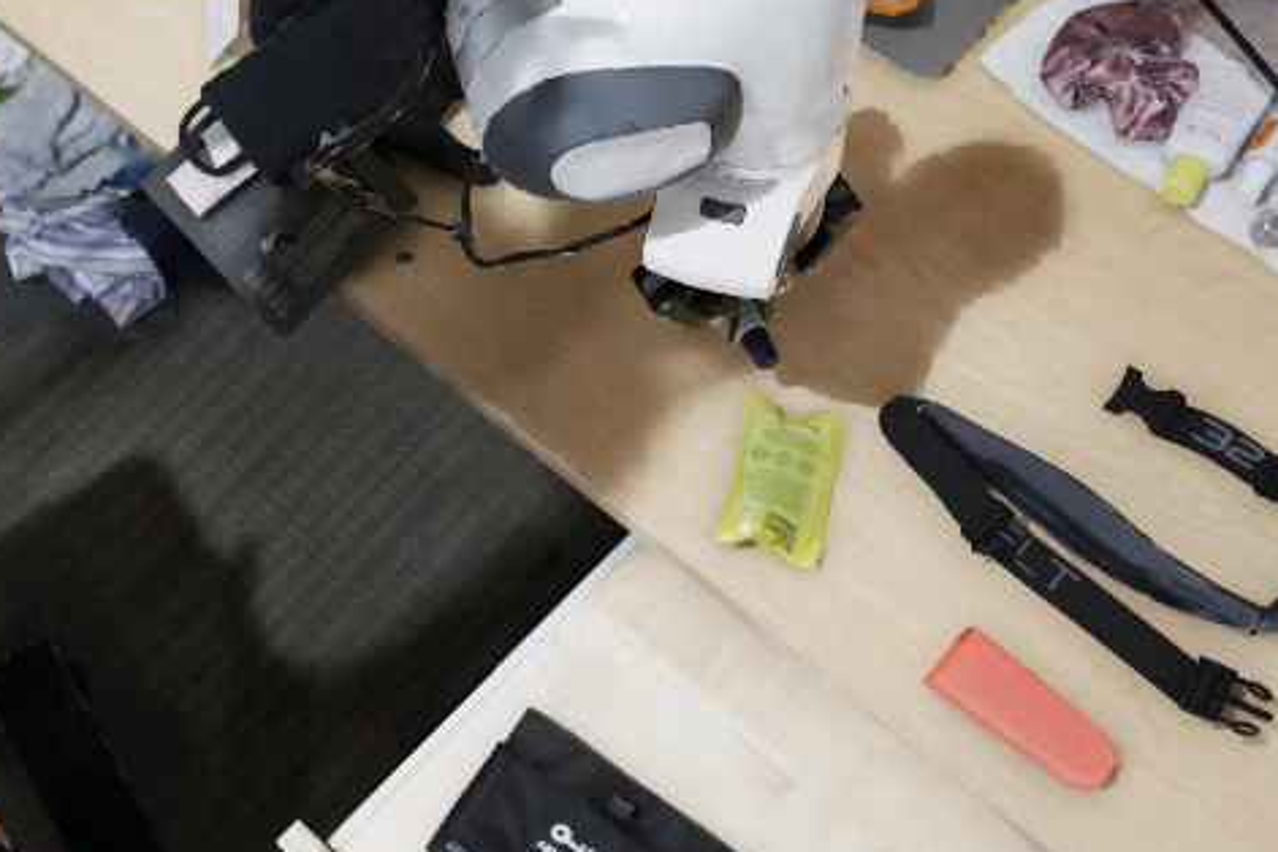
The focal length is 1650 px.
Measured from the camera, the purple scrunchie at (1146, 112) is 41.2 inches away.
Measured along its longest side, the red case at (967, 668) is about 4.2 inches.
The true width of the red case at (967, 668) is 1.6 inches.
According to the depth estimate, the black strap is 37.3 inches from the camera.
